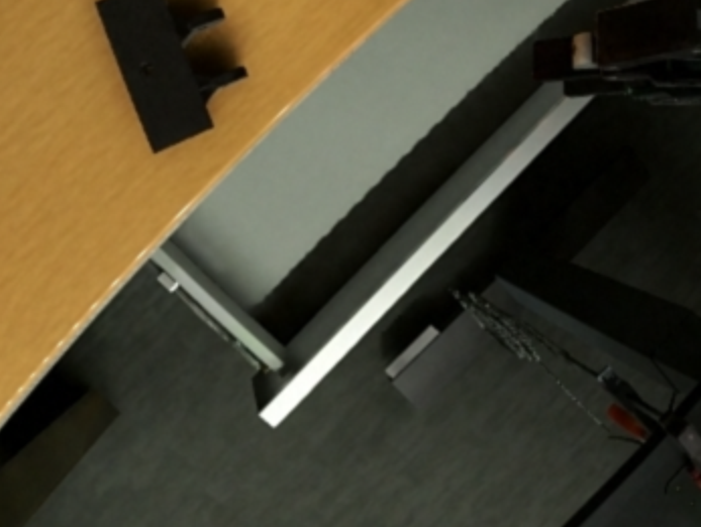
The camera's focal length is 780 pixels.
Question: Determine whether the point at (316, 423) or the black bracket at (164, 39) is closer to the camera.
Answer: Should be the black bracket at (164, 39).

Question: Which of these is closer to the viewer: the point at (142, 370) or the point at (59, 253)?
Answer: The point at (59, 253) is closest.

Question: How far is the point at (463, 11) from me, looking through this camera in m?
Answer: Estimated at 0.642 meters.

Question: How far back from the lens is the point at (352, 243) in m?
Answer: Somewhere near 0.661 meters.

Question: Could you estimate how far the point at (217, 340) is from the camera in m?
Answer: Looks like 1.370 meters.

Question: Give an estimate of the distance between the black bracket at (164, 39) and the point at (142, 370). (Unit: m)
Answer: Roughly 1.089 meters in a straight line.

